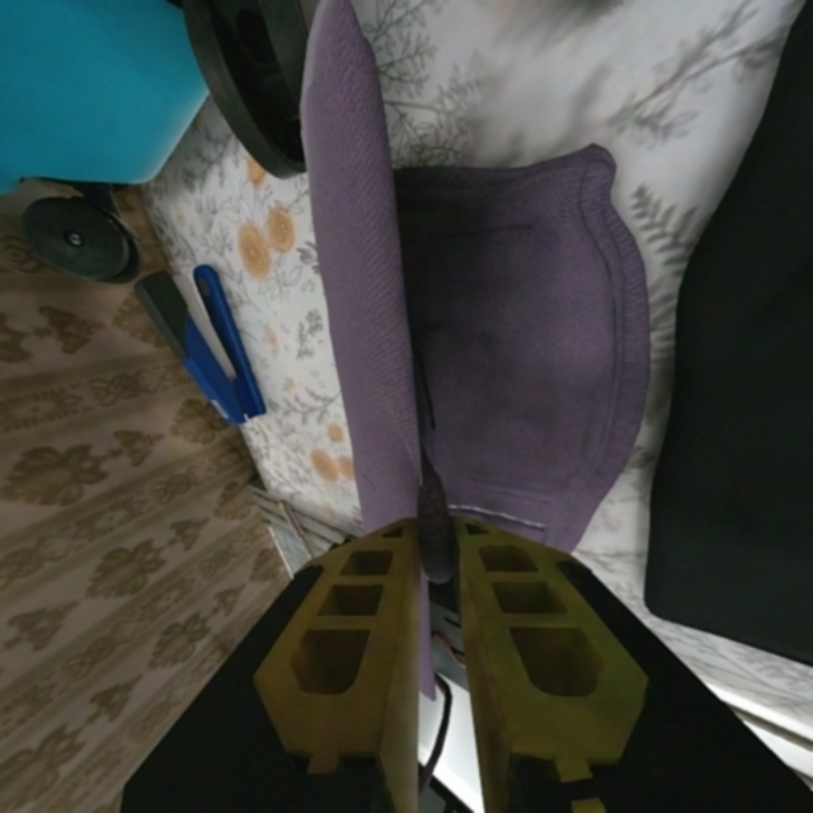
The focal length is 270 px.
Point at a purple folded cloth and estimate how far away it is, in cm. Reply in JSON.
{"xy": [548, 386], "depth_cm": 13.0}
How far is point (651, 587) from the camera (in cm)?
13.5
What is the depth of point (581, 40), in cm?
9.1
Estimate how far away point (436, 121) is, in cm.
12.0
